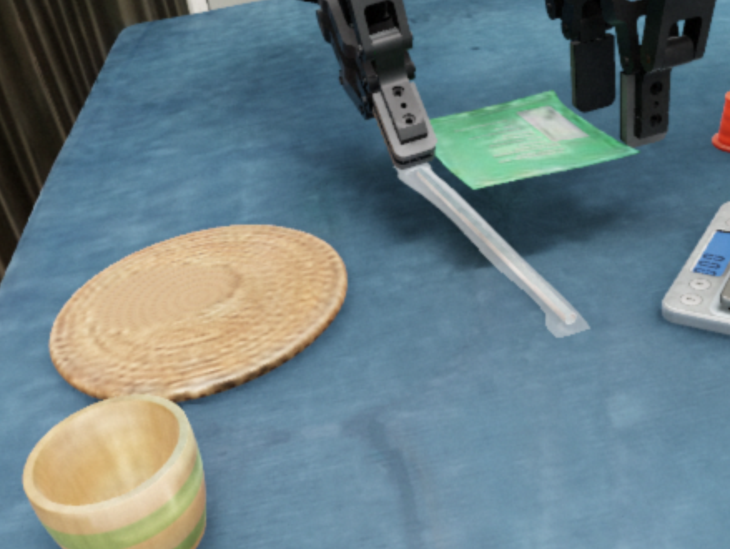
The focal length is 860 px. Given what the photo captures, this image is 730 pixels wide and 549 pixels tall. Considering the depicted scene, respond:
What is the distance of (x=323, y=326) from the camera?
41.5cm

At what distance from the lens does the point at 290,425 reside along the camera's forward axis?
36.6 centimetres

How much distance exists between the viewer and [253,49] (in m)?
0.841

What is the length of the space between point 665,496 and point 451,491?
2.98 inches

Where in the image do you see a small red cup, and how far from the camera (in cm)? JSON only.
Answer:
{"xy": [729, 138], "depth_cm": 50.6}

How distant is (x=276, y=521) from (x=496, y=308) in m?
0.153

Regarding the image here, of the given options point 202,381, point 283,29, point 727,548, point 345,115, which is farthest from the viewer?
point 283,29

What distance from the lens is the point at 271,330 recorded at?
0.416 meters

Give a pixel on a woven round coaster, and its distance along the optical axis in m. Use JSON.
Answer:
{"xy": [108, 333], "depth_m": 0.438}

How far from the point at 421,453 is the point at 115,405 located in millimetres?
119

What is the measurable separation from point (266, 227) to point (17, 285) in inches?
5.92

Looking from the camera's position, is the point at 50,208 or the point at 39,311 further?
the point at 50,208

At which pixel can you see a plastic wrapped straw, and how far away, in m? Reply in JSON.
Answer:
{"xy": [483, 235], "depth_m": 0.461}

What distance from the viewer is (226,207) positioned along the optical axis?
554 millimetres

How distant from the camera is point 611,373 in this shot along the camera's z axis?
0.360 meters

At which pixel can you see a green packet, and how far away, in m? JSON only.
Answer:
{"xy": [466, 150], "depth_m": 0.431}

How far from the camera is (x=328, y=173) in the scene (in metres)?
0.572

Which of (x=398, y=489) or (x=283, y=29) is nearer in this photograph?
(x=398, y=489)

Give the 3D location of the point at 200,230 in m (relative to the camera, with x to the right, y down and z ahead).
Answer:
(-0.101, -0.027, 0.533)

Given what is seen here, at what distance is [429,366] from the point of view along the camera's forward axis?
15.10 inches

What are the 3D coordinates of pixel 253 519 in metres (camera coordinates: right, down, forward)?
(-0.042, 0.092, 0.323)
